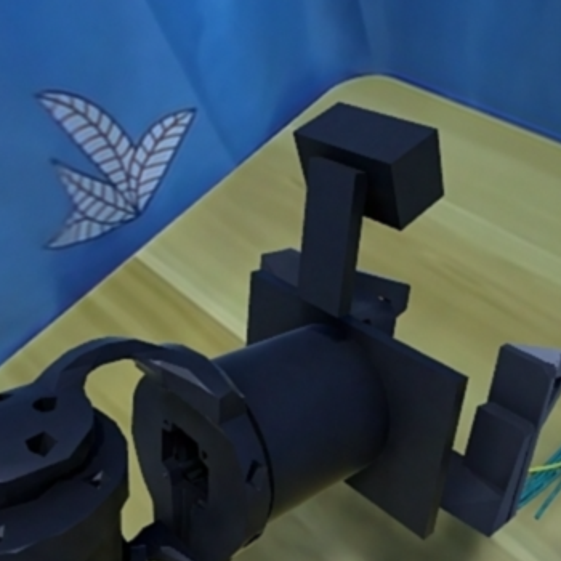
the spot at (516, 258) range from camera	43 centimetres
range the spot at (255, 327) to the spot at (516, 258)	23 centimetres
the spot at (295, 526) camera depth	37 centimetres
